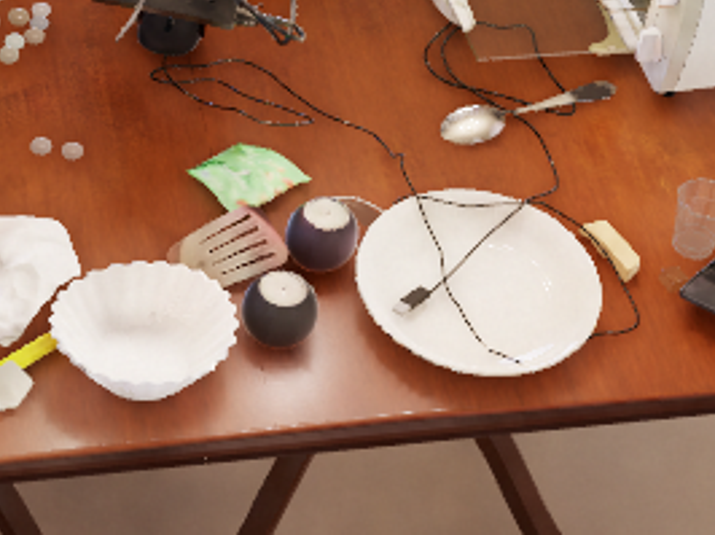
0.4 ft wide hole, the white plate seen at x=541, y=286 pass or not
No.
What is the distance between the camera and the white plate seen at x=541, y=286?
Approximately 7.1 ft.
